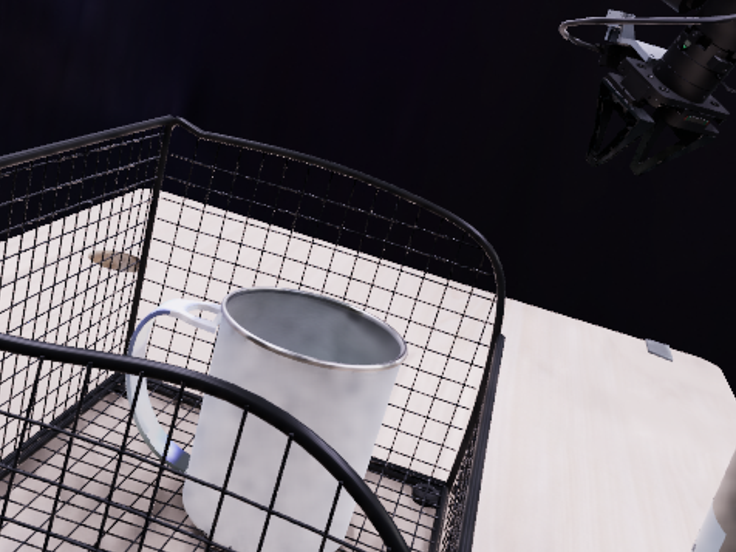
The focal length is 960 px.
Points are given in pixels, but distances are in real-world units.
Distance from point x=657, y=334 to point x=725, y=166?
0.31 m

Distance from point x=220, y=255 to point x=288, y=543?
0.46 m

Distance from point x=453, y=169 to point x=54, y=138?
0.87 m

How far does the camera sit from point x=453, y=169?
1.85 m

Tell me which of point x=54, y=138 and point x=520, y=529 sits nearer to the lens.
Point x=520, y=529

